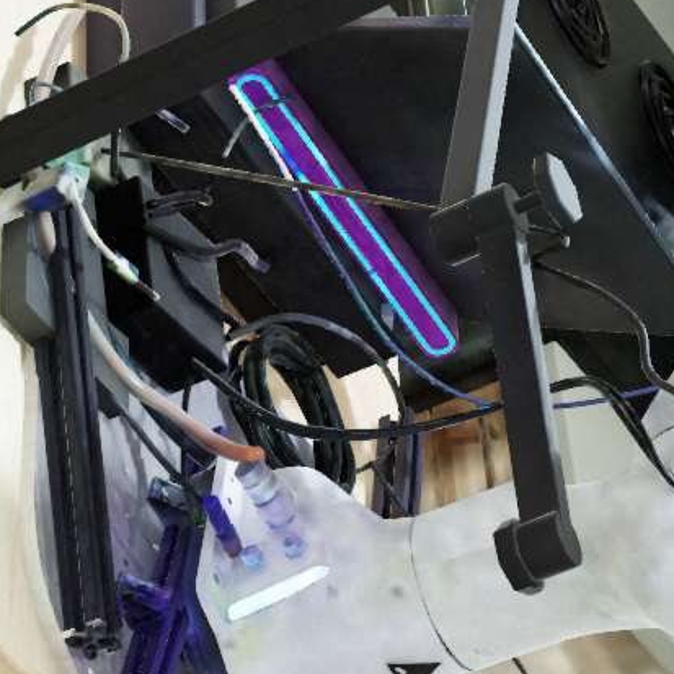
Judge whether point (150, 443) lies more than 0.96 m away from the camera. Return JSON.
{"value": true}

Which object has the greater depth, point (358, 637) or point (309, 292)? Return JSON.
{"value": "point (309, 292)"}

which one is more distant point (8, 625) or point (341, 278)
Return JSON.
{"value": "point (341, 278)"}

